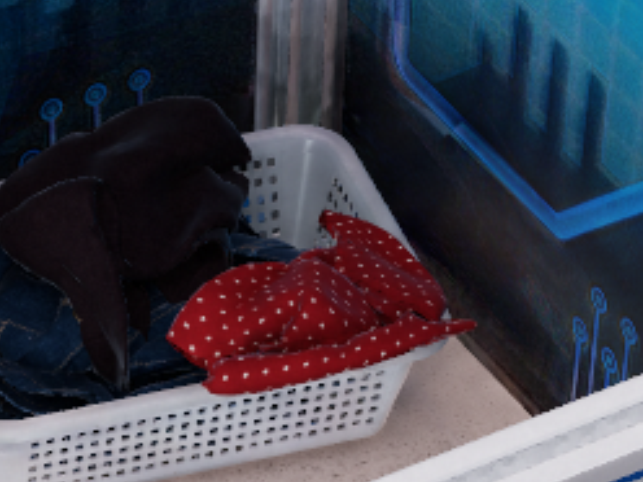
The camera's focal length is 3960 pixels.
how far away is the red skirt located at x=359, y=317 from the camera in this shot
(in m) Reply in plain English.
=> Roughly 2.63 metres from the viewpoint.
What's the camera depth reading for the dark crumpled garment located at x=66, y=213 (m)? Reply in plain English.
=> Around 2.68 metres.
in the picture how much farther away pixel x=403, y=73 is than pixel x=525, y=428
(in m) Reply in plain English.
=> by 1.60 metres
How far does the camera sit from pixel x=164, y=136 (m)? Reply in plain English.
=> It's roughly 2.76 metres from the lens.
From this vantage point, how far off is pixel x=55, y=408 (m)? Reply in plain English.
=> Its depth is about 2.67 metres.
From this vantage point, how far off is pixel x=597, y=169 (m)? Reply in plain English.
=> Estimated at 2.65 metres.
